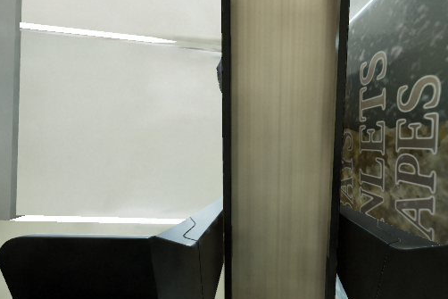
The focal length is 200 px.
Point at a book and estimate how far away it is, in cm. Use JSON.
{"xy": [306, 78], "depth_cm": 7.3}
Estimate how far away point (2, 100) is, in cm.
121.7
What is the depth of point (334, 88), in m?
0.073
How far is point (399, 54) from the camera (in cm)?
9.8
